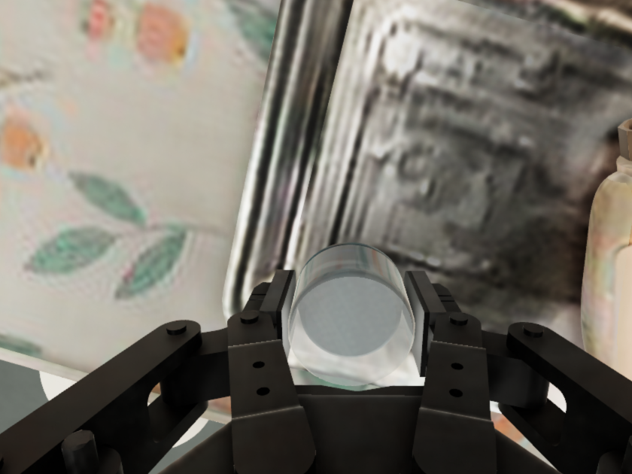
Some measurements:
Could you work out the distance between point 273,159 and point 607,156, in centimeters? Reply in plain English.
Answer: Going straight from point 273,159 to point 607,156 covers 13.7 centimeters.
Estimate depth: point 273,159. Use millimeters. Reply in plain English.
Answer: Point 273,159 is at a depth of 165 millimeters.
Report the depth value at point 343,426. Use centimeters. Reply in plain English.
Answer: Point 343,426 has a depth from the camera of 8.0 centimeters.
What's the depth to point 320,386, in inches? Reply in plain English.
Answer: Along the camera's viewing axis, point 320,386 is 3.7 inches out.
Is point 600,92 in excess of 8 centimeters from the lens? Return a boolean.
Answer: True
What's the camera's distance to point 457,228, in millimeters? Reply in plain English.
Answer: From the viewpoint of this photo, point 457,228 is 184 millimeters away.
